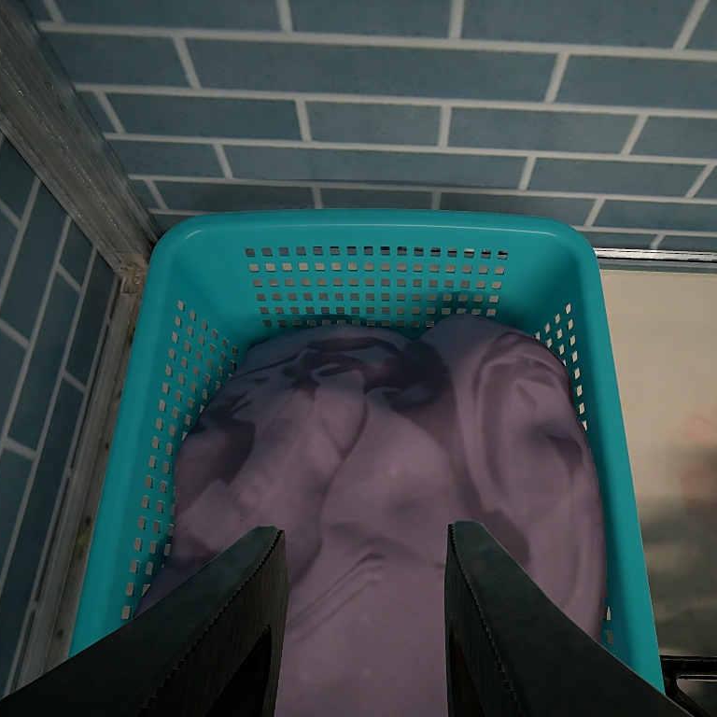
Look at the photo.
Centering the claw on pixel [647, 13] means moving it thirteen centimetres to the right and eleven centimetres up.
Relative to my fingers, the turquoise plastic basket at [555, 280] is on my right.
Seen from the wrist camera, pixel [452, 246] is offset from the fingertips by three centimetres to the right.
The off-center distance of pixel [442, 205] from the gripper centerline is three centimetres to the right.
